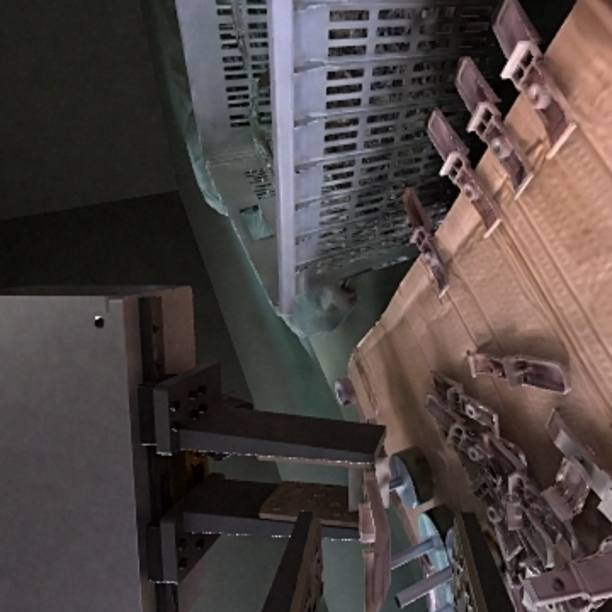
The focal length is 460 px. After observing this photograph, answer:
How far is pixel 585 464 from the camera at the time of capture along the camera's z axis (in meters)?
0.248

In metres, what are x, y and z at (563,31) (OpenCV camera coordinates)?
(0.119, -0.126, 0.186)

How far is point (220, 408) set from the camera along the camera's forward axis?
21.1 cm

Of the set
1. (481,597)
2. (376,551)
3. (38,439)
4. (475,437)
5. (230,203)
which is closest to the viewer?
(481,597)

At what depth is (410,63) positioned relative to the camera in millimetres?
564

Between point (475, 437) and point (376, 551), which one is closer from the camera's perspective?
point (376, 551)

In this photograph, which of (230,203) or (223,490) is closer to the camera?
(223,490)

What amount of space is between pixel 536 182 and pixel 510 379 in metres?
0.132

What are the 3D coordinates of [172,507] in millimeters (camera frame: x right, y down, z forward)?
(-50, 80, 200)

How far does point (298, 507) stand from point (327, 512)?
12 mm

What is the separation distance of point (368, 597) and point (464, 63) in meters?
0.285

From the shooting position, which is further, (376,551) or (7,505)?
(7,505)

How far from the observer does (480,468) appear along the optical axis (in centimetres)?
37.1

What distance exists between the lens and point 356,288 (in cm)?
144.5

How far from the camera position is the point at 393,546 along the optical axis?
6.137 feet

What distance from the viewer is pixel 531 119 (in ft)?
0.730

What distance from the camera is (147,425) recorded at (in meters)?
0.189

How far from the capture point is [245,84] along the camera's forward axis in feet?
3.467

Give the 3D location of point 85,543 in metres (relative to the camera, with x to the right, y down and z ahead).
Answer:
(-0.082, 0.093, 0.203)

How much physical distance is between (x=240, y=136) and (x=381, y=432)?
1088 mm

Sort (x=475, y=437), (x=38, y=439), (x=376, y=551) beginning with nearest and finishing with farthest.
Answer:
(x=376, y=551), (x=38, y=439), (x=475, y=437)

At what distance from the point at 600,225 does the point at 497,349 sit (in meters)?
0.141

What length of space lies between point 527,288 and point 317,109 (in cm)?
40.0
